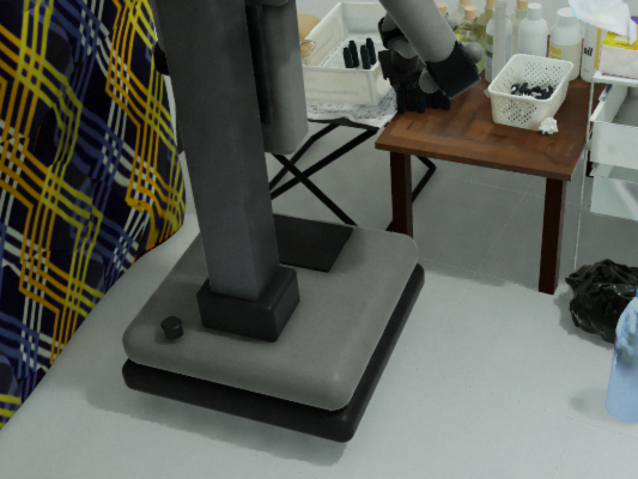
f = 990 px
Input: What depth does the camera see the white perforated basket at pixel (496,89) at?
Output: Around 211 cm.
Input: Is the blue capped water bottle at pixel (626,384) more remote from the camera than the folding camp stool at pixel (362,115)? (Y/N)
Output: N.
Input: the depth at the white measuring cylinder at pixel (499,10)?
Output: Around 208 cm.
Input: If you stretched a string from the tissue box at pixel (619,50) straight to pixel (603,298), how long would it be?
Output: Around 49 cm.
Input: Camera-to-tissue box at pixel (619,50) range?
Output: Around 191 cm.
Input: Distance of pixel (76,270) from the lens?
Output: Around 214 cm.
Input: What distance is pixel (157,213) from the camera at?
Output: Around 233 cm.
